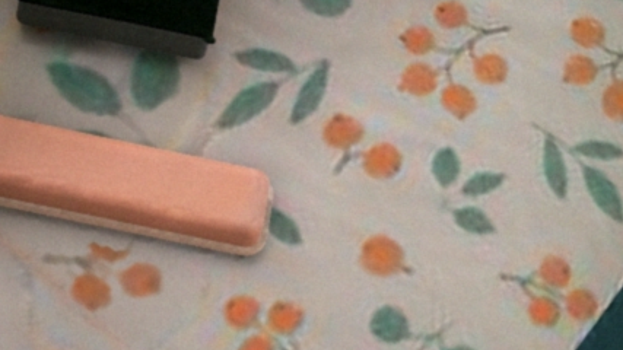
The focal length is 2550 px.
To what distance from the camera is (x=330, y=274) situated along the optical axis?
1416 millimetres

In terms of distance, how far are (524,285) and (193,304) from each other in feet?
0.625

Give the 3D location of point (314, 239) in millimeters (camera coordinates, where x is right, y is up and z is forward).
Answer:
(2, -36, 1425)

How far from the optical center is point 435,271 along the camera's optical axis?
4.691 feet

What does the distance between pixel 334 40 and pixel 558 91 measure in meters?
0.136

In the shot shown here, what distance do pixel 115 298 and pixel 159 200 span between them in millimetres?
59

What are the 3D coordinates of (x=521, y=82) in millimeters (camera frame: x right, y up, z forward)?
(124, 55, 1504)

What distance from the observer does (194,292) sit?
4.575 ft

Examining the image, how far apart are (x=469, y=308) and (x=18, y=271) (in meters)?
0.251

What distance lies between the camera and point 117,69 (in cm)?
145.4

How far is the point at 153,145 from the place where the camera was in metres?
1.435

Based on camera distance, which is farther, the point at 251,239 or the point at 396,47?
the point at 396,47

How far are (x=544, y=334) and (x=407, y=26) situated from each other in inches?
8.22

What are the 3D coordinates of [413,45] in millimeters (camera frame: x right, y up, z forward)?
(60, 76, 1501)

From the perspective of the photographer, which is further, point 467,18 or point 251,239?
point 467,18

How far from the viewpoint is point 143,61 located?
57.48 inches

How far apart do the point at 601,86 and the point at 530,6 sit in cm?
6.6

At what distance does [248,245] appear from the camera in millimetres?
1408

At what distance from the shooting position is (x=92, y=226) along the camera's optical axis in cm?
140.2

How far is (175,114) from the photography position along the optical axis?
4.748 ft
